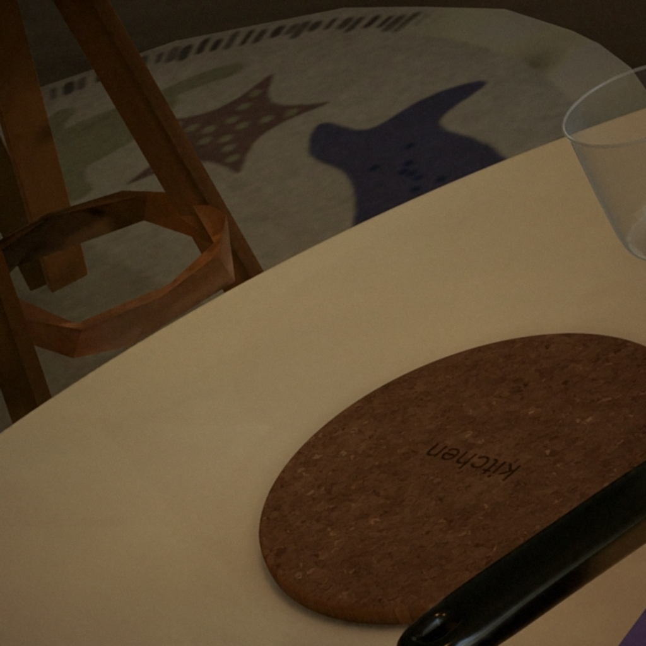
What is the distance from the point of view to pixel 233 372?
1226mm

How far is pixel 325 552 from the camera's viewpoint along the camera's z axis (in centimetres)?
104.0

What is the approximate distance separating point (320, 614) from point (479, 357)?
0.165 m

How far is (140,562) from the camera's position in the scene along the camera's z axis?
1.106 m

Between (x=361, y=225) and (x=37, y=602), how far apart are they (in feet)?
0.996

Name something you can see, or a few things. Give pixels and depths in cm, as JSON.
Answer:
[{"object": "saucepan", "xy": [587, 551], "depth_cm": 77.0}]

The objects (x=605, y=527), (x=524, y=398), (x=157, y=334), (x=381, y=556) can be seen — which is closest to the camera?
(x=605, y=527)

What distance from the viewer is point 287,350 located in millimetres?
1225

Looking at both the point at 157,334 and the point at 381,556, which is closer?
the point at 381,556

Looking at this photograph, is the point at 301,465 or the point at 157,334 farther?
the point at 157,334

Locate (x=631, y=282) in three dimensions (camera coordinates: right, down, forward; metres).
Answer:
(0.140, -0.018, 1.161)

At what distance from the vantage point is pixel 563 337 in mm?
1120

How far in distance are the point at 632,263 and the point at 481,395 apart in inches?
4.71

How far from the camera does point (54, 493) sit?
1.187 metres

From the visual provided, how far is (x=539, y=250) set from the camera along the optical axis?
48.03 inches

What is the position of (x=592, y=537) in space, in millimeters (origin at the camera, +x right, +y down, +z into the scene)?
(81, 65, 774)

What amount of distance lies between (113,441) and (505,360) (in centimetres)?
20.3

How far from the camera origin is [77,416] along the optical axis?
1246 mm
